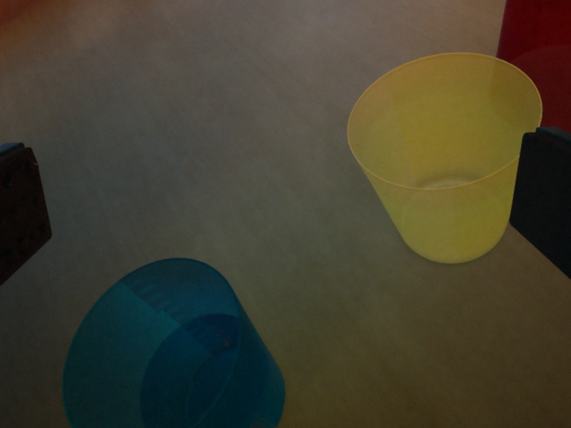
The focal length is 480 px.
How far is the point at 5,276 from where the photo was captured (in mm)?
83

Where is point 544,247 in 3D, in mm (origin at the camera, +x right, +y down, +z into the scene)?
(46, 6, 86)

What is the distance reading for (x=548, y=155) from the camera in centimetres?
8.4

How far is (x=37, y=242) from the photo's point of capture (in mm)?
94

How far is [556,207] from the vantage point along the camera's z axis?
0.268 ft

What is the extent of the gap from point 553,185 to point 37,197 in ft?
0.31

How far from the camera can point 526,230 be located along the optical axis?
9.2 centimetres

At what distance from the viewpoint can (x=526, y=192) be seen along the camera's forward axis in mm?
92

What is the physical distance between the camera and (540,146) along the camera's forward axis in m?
0.09

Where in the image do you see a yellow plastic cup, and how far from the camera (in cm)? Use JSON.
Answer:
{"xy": [465, 121], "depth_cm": 24.2}

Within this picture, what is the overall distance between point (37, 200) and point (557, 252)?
3.76 inches

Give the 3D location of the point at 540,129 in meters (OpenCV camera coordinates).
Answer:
(0.049, -0.016, 0.092)

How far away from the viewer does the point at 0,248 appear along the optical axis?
0.270 ft
